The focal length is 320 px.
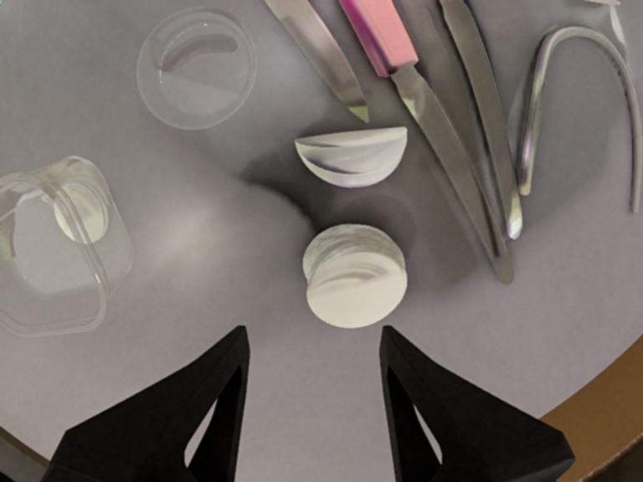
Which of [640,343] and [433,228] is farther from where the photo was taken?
[640,343]

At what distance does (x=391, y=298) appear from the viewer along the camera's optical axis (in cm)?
17.1

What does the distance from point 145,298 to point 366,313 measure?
5.84 inches

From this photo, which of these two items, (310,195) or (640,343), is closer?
(310,195)

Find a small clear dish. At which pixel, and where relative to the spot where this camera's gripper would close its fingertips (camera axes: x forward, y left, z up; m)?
(193, 65), offset (0.022, 0.061, 0.123)

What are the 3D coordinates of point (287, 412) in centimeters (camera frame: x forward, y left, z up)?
(26.8, 3.1, -15.7)

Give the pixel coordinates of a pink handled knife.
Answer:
(384,19)

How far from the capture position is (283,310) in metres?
0.210

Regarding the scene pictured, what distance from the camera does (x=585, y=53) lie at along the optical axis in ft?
0.450

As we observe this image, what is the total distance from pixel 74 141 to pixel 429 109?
0.658 ft

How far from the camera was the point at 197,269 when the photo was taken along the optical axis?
0.191m

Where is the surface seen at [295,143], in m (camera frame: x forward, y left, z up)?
(0.155, 0.013, 0.048)

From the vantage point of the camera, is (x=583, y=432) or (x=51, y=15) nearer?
(x=51, y=15)

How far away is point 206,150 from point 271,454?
32.7cm

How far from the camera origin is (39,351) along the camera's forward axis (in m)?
0.224

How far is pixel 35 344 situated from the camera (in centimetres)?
22.0

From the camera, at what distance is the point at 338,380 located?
0.248m

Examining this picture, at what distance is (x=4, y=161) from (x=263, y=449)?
0.362 m

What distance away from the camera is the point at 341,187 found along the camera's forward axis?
0.174 meters
